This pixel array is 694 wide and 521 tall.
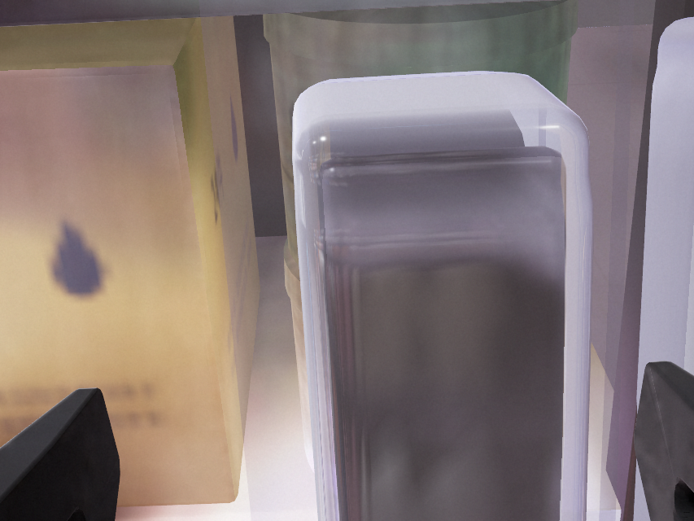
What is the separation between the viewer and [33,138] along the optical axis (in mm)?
341

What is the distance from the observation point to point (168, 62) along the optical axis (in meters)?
0.33

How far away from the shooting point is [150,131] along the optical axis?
34.0 cm

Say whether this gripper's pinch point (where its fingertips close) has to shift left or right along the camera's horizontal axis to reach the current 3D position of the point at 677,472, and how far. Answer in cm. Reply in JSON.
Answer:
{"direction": "right", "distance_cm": 3.3}

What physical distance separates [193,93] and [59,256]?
0.08 m

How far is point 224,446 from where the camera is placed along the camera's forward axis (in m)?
0.41

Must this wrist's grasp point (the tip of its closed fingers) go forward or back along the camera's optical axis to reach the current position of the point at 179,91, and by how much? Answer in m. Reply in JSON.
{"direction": "forward", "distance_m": 0.219}

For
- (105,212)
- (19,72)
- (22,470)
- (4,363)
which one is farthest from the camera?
(4,363)

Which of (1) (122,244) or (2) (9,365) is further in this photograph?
(2) (9,365)

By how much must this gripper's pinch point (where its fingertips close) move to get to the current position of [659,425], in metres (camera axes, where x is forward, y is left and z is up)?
(-0.009, -0.033, 0.000)

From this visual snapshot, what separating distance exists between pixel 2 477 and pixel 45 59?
27.6 cm

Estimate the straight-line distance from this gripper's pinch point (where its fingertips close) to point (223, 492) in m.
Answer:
0.32

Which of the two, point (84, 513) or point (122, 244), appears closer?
point (84, 513)

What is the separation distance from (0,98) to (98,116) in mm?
34

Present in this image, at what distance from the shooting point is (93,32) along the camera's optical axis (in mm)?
368

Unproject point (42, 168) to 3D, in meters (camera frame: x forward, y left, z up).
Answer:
(0.346, 0.113, 0.034)

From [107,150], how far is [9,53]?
0.169 ft

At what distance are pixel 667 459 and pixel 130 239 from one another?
0.927 feet

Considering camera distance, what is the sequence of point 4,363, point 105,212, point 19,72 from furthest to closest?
point 4,363
point 105,212
point 19,72

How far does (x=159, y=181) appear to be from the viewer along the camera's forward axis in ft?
1.15

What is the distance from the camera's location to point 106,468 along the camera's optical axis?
115 millimetres

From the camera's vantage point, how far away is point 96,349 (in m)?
0.38

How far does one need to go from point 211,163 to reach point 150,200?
0.05 m

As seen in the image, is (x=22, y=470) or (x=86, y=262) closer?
(x=22, y=470)

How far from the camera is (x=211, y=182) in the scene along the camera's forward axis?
1.296ft

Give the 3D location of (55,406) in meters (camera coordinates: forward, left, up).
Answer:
(0.107, 0.033, -0.017)

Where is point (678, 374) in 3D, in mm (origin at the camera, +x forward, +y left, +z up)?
(106, -38, -13)
